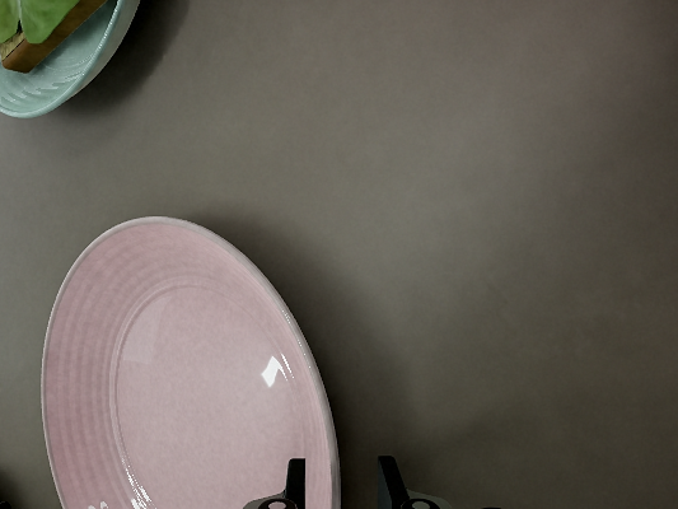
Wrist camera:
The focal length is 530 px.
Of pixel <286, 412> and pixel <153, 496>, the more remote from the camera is pixel <153, 496>.
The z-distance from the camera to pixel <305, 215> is 23 cm.
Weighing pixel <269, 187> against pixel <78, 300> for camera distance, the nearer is pixel <269, 187>.
